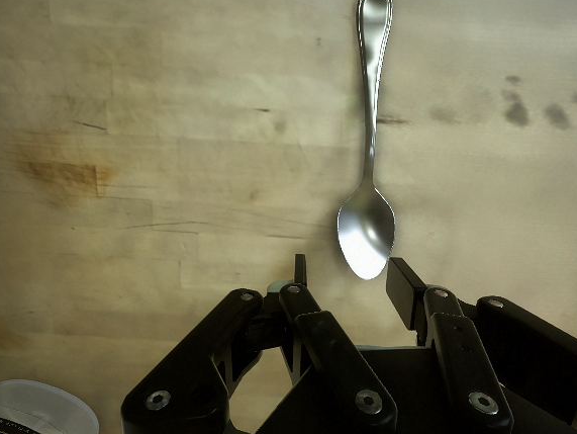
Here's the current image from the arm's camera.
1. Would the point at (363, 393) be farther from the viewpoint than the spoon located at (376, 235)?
No.
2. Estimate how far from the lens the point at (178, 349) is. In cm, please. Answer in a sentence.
The point at (178, 349) sits 8.6 centimetres from the camera.
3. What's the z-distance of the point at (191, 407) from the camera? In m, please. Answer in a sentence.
From where the picture was taken, the point at (191, 407) is about 0.069 metres away.
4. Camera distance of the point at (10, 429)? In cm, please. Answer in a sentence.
From the lens, the point at (10, 429) is about 21.9 centimetres away.
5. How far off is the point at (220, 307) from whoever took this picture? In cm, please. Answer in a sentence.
In camera coordinates, the point at (220, 307) has a depth of 10.6 centimetres.
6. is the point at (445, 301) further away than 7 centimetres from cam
Yes.
